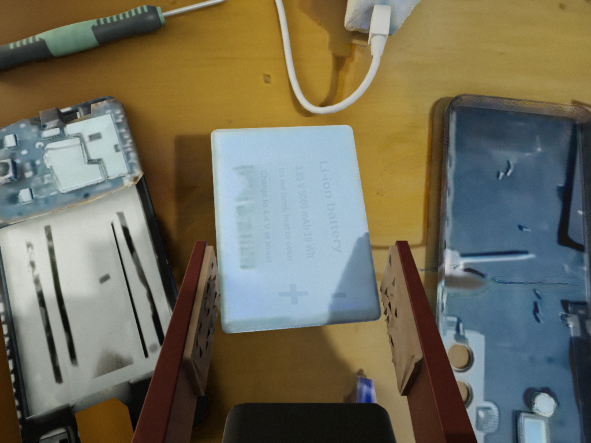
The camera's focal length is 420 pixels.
From the camera's viewpoint, the closer of the green screwdriver located at column 13, row 52 and the phone battery located at column 320, row 222 is the phone battery.
From the camera's viewpoint, the closer of the white charging cord located at column 289, row 56 and the white usb plug located at column 377, row 36 is the white usb plug.
From the camera's viewpoint, the closer of the phone main circuit board located at column 97, row 164 and the surface at column 306, row 148 is the surface at column 306, row 148.
From the camera's viewpoint, the closer of the surface at column 561, row 206 and the surface at column 166, row 353 is the surface at column 166, row 353.
From the camera's viewpoint, the closer of the surface at column 475, row 46 and the surface at column 6, row 425 is the surface at column 6, row 425.
The z-distance from the camera to the surface at column 527, row 62 is 22.7 centimeters.
